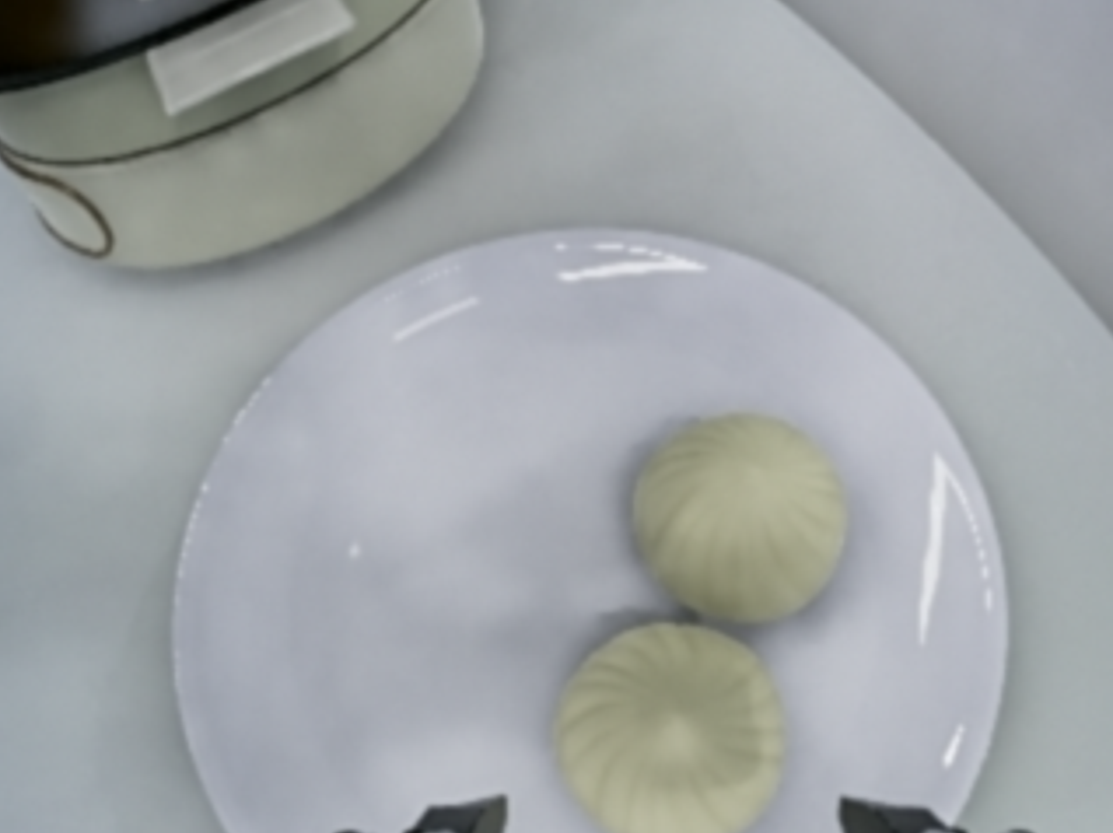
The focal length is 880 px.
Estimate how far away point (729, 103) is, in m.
0.43
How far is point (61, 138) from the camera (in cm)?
28.6
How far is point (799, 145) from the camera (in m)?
0.42
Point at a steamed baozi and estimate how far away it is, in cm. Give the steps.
Location: (708, 530)
Edges: (633, 518), (847, 518)
Apparent size = 847 − 633 = 214 px
Real size ≈ 7.5 cm
Depth = focal length × real size ÷ apparent size = 880 × 7.5 ÷ 214 = 30.8 cm
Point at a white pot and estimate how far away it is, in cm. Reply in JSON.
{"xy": [306, 19], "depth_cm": 26.3}
